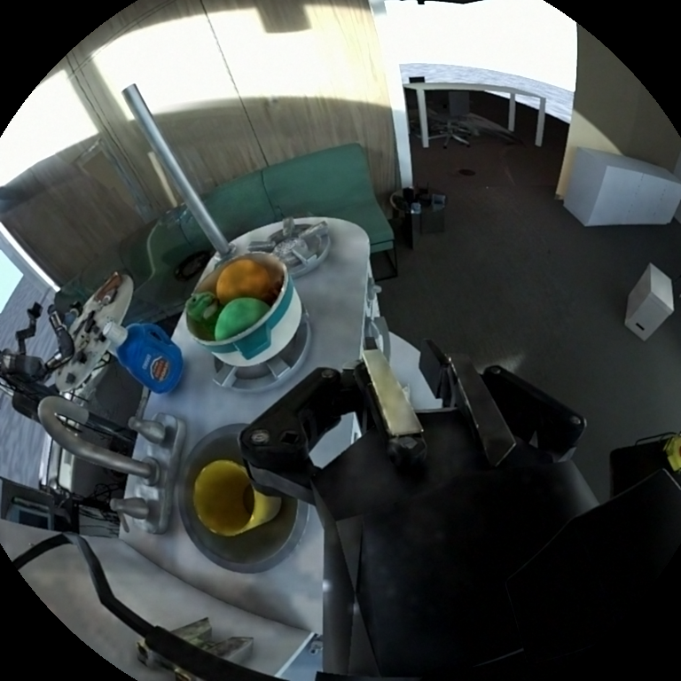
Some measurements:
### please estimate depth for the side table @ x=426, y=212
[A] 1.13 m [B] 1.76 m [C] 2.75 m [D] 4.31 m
B

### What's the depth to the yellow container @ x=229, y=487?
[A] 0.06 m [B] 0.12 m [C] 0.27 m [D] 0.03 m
C

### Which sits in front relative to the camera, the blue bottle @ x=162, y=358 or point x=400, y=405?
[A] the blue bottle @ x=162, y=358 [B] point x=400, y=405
B

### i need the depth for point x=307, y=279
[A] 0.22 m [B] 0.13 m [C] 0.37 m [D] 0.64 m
C

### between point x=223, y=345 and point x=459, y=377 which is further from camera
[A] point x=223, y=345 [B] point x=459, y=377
A

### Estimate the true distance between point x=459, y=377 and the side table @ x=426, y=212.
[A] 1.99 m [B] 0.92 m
A

